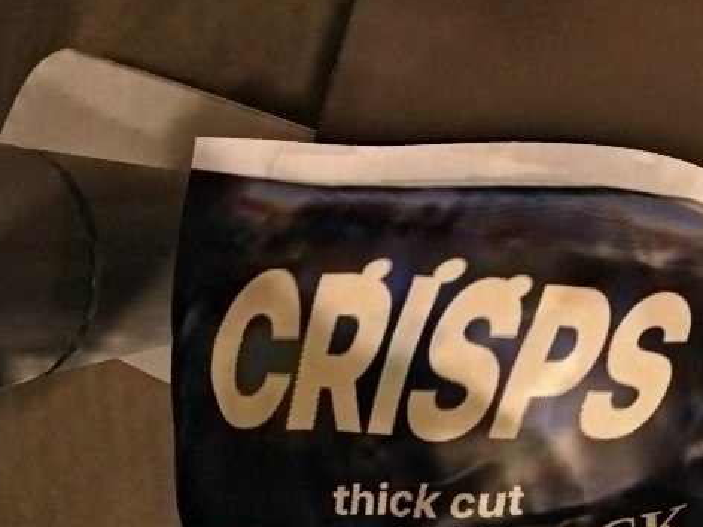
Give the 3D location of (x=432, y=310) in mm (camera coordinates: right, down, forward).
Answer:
(17, 10, 143)

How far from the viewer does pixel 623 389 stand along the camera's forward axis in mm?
135

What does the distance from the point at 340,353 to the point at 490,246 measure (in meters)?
0.039

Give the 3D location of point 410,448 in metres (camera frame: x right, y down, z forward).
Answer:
(0.011, 0.038, 0.137)

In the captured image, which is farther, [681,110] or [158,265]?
[158,265]

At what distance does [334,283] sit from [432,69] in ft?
0.209

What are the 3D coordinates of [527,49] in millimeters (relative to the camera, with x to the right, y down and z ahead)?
(44, -55, 166)

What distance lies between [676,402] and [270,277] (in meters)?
0.095

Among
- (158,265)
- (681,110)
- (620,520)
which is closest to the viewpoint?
(620,520)

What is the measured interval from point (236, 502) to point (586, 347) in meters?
0.084

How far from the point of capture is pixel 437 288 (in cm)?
14.4

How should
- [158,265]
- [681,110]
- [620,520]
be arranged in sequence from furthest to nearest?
[158,265] → [681,110] → [620,520]

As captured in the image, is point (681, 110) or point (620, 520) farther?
point (681, 110)

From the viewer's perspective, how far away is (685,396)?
0.450 ft

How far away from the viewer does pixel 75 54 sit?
841 millimetres

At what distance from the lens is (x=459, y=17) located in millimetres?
170

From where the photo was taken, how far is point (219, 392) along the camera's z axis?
5.94 inches

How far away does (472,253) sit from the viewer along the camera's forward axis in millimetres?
145

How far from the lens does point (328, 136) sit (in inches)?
7.00

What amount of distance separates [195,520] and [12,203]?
0.860 feet

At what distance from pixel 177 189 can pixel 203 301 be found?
0.433 m

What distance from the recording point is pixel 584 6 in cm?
16.3
